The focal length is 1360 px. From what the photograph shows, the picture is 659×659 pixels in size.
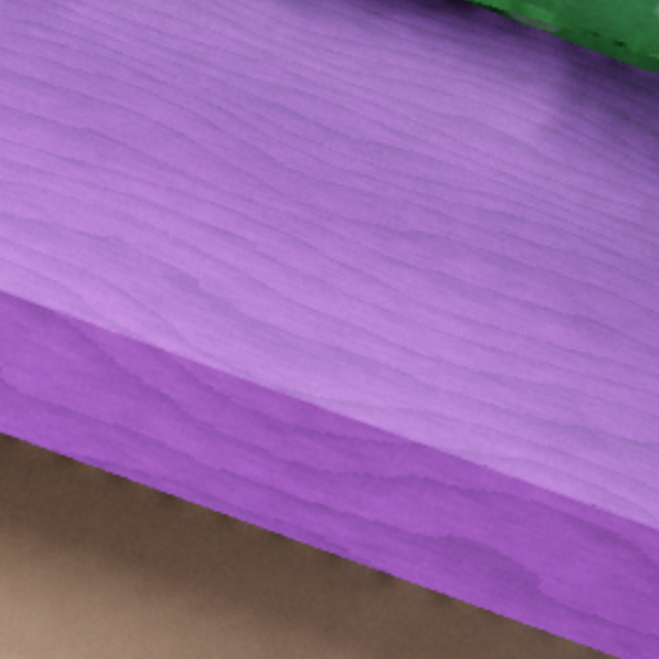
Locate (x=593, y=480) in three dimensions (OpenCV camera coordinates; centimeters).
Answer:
(2.8, 1.6, 14.5)

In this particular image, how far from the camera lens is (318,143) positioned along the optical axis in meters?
0.182

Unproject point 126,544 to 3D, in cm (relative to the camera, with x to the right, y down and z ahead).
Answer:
(-3.6, 3.8, 23.6)

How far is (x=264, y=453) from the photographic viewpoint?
14.7 centimetres

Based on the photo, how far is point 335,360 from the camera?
148 mm

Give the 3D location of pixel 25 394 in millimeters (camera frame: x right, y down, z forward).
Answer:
(-33, 7, 148)

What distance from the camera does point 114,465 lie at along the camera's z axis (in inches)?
5.98

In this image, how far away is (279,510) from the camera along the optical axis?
15.1 cm

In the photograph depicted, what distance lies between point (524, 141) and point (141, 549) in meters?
0.097

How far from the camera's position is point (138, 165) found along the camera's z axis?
0.544ft

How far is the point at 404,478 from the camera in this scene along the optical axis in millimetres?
145

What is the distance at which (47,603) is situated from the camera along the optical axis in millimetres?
221

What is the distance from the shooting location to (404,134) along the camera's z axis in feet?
0.627
